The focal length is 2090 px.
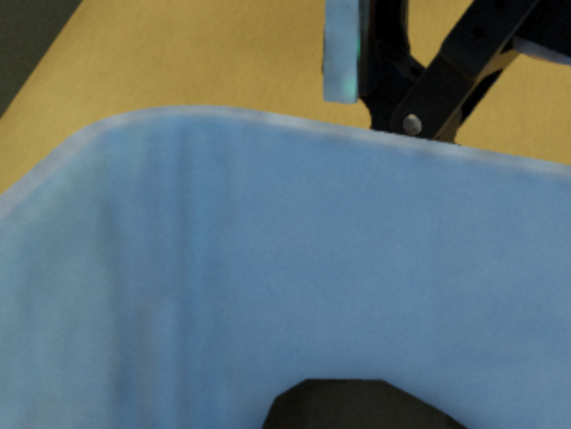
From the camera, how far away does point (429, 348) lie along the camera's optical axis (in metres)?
0.396

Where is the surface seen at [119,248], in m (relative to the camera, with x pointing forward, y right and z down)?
(0.396, -0.031, 0.006)

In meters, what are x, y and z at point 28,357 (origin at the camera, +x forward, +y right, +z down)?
(0.366, -0.045, 0.025)

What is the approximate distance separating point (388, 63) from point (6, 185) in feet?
0.906

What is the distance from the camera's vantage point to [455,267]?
38.8 centimetres

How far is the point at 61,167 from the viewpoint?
373 mm

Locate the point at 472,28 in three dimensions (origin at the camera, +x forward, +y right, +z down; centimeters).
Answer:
(49.6, 4.4, -4.4)

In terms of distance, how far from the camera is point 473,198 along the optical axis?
0.383m

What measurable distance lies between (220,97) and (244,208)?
17.64 inches

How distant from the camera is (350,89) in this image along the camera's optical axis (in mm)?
514

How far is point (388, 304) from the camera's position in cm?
39.6

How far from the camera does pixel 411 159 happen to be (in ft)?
1.261

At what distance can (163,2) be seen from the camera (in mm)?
941

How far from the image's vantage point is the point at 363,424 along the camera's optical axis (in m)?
0.398
